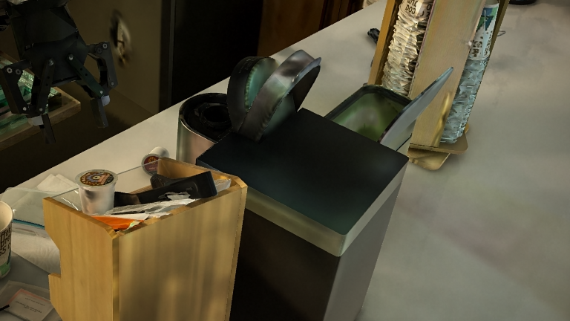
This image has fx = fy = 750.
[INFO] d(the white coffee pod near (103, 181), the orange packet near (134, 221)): 15.5 centimetres
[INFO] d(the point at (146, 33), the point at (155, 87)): 21.5 centimetres
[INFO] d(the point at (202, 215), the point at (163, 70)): 209.5 centimetres
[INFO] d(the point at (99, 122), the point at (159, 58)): 189.0 centimetres
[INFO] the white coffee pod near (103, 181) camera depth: 90.3 centimetres
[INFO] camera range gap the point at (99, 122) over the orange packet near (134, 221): 18.7 centimetres
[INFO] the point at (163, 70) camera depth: 284.7 centimetres
